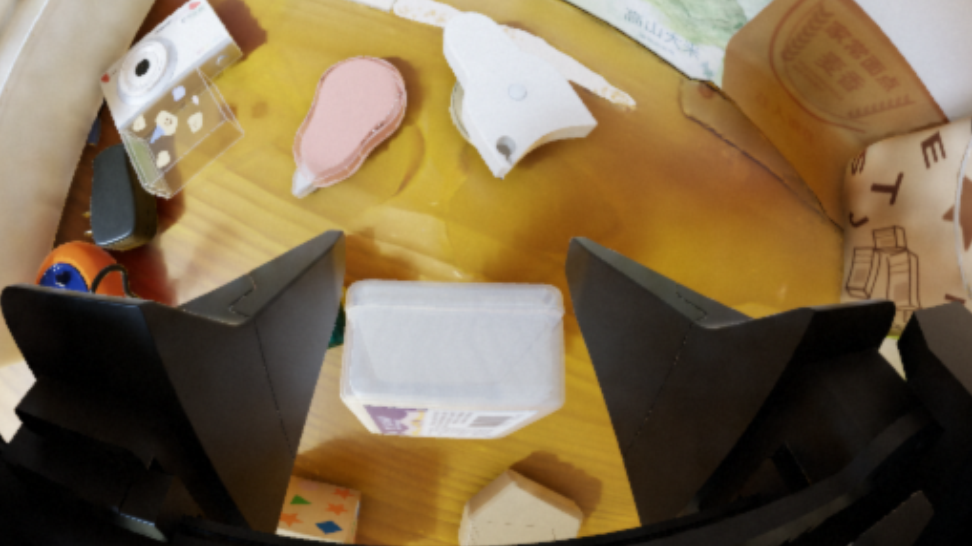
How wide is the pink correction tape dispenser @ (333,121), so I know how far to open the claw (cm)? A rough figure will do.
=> 4 centimeters.
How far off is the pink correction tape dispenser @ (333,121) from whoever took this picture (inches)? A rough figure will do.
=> 8 inches.
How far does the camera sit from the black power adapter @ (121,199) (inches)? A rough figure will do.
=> 8 inches.
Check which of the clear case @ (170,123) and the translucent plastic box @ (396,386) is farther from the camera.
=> The clear case.
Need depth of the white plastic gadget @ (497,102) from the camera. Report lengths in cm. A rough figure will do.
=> 19 centimeters.
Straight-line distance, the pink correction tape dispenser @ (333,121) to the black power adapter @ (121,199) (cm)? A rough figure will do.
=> 13 centimeters.
